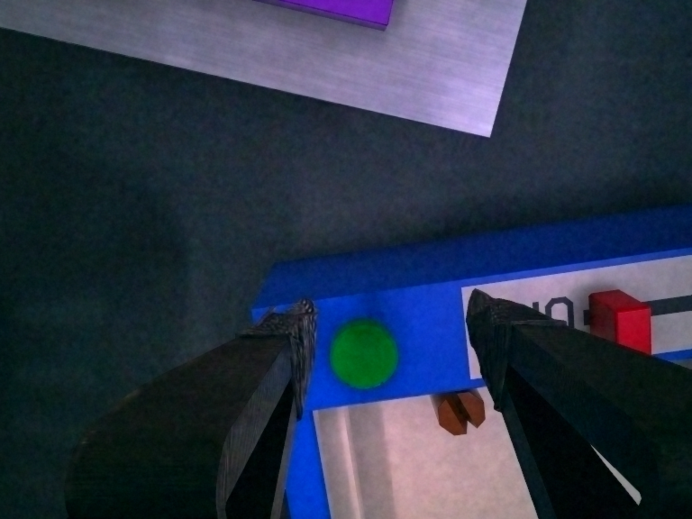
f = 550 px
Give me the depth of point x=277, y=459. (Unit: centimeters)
approximately 11.3 centimetres
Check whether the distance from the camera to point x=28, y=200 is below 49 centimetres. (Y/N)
Y
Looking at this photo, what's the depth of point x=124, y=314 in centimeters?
approximately 27.5 centimetres
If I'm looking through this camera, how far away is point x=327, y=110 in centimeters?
approximately 25.4 centimetres
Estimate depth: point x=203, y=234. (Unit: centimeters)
approximately 26.7 centimetres
